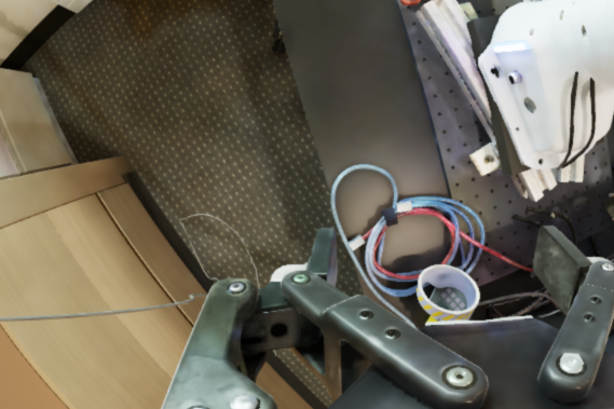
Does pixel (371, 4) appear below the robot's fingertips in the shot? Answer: nope
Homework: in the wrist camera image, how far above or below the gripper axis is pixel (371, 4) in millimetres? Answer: up by 157
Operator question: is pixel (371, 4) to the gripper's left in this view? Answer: yep
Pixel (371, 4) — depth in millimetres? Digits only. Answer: 490
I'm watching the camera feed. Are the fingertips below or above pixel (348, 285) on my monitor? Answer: above
